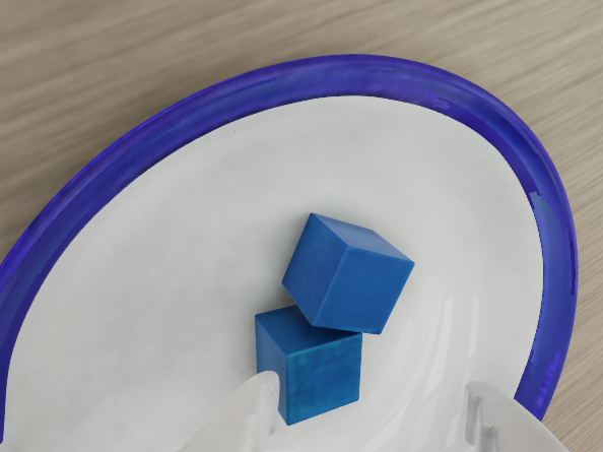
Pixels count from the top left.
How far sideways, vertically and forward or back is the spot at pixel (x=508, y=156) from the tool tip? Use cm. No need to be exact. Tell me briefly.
Go 3 cm to the right, 5 cm up and 2 cm forward.

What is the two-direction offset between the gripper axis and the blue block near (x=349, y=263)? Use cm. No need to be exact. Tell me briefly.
The move is 0 cm to the left and 3 cm up.

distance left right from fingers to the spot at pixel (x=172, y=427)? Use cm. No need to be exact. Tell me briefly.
Roughly 4 cm to the left for the spot at pixel (x=172, y=427).

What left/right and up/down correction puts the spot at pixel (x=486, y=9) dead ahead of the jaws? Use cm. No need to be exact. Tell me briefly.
Shift 4 cm to the right and 8 cm up.

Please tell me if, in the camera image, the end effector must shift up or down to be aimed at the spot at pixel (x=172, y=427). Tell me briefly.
Needs to go down.

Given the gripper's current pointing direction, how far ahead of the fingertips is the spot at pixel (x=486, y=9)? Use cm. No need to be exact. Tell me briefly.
Approx. 6 cm.

